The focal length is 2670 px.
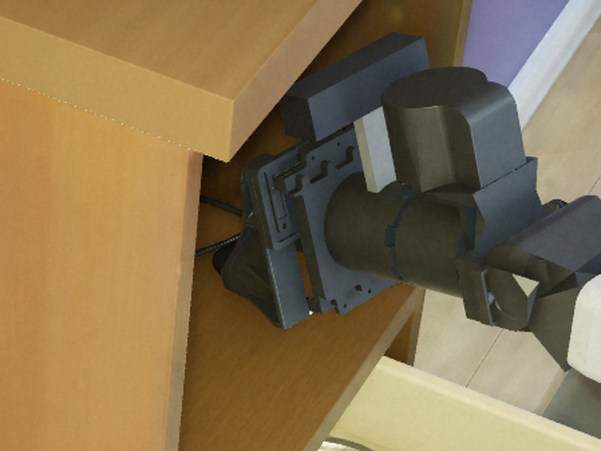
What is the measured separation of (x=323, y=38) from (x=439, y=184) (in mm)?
228

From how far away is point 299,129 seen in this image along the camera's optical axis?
1.43 metres

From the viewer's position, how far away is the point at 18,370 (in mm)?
1261

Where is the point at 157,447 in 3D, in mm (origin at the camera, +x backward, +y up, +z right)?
(-1249, -104, -67)

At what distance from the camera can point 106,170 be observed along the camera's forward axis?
45.66 inches

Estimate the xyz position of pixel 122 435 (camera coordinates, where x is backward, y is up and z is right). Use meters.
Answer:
(-1.255, -0.099, -0.084)

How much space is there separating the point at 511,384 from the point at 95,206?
79.37 inches

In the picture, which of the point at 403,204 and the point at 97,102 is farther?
the point at 403,204

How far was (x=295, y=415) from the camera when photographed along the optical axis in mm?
1508

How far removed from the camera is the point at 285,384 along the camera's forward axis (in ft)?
5.01

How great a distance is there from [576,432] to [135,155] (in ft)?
1.72

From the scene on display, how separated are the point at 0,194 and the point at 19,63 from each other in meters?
0.08

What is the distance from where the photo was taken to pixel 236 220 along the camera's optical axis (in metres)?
1.63

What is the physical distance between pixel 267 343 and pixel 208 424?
0.08m

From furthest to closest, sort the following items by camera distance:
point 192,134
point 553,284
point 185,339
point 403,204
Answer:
point 403,204, point 553,284, point 185,339, point 192,134

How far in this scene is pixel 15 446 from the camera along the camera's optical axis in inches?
50.94

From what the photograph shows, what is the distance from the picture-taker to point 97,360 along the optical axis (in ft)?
4.04

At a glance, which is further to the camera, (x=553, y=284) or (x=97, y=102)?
(x=553, y=284)

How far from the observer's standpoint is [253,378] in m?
1.53

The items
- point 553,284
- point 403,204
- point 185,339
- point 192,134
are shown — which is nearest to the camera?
point 192,134

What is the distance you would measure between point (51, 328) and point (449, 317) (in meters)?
2.02

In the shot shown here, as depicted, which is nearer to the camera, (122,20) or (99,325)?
(122,20)

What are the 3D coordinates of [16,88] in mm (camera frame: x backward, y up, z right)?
(-1155, 59, -123)
